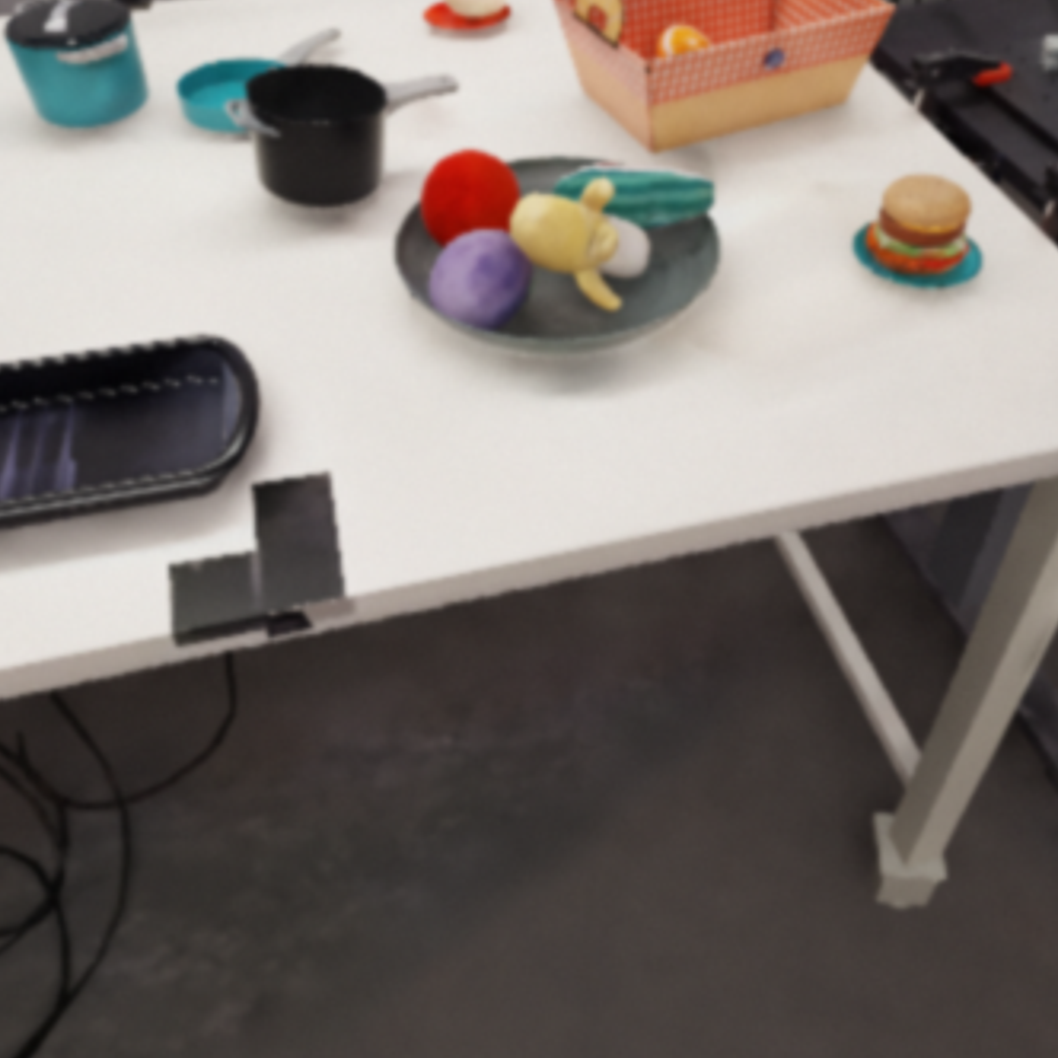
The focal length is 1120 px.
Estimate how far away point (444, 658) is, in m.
1.541
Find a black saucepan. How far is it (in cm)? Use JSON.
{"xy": [323, 132], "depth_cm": 89.1}
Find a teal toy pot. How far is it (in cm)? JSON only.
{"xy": [84, 84], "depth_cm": 102.3}
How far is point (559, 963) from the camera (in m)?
1.246
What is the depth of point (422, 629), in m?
1.576
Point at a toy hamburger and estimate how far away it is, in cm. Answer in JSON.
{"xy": [916, 195], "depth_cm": 85.0}
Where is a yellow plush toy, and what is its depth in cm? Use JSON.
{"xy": [591, 256], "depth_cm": 83.1}
